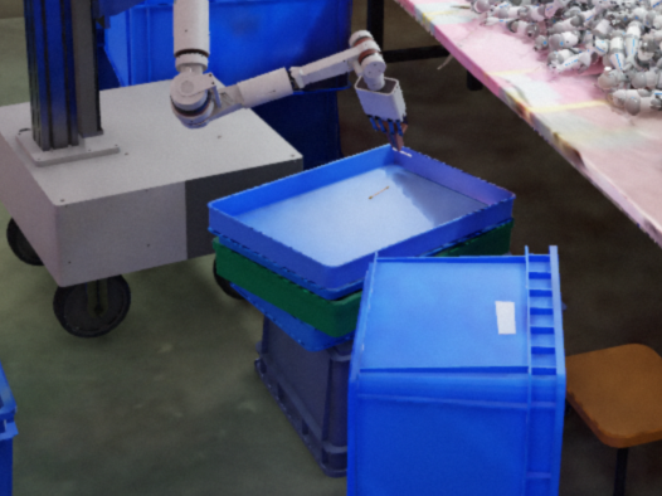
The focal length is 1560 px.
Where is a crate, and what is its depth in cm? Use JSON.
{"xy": [500, 361], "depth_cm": 252.7}
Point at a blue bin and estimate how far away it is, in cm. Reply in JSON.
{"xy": [442, 203], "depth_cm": 332.6}
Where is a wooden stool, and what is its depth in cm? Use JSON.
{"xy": [614, 393], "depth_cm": 312.6}
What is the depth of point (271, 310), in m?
3.113
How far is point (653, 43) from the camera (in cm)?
316.3
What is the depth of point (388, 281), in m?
2.766
